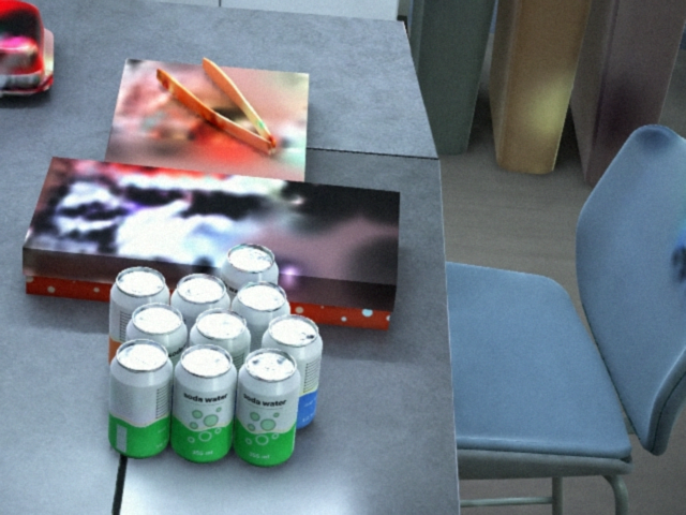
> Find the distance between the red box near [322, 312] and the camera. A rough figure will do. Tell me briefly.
2.2 metres or so.
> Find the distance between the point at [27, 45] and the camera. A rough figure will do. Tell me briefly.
2.6 metres or so.
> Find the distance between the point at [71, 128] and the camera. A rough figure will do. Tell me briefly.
2.6 metres or so.
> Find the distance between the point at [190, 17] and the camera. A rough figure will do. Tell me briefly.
2.9 metres or so.
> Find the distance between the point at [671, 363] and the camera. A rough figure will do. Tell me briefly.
2.6 metres or so.
